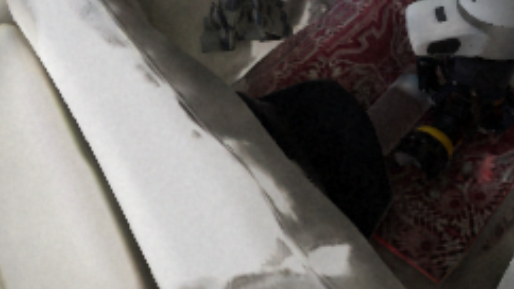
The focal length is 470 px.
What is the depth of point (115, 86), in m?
0.443
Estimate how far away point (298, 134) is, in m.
0.543
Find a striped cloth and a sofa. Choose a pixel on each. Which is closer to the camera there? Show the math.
Striped cloth: at (221, 22), depth ≈ 94.3 cm
Sofa: at (241, 230), depth ≈ 34.8 cm
Depths: 34.8 < 94.3
Closer: sofa
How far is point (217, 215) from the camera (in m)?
0.356
